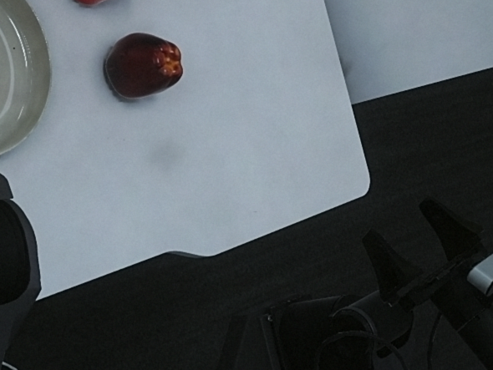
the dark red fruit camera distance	101 cm
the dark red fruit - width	9 cm
